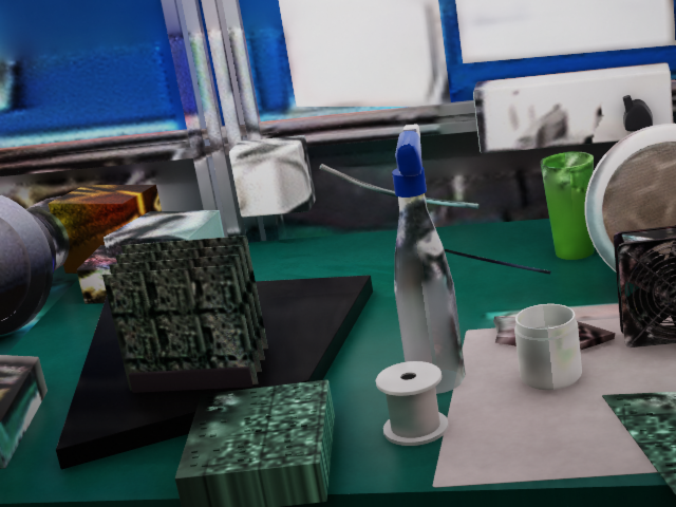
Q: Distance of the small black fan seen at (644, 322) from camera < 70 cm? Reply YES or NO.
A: NO
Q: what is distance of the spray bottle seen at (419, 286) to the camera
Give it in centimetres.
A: 124 cm, roughly.
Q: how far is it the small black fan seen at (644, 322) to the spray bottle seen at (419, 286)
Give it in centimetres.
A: Approximately 26 cm.
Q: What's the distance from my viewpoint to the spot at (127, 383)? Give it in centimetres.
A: Roughly 137 cm.
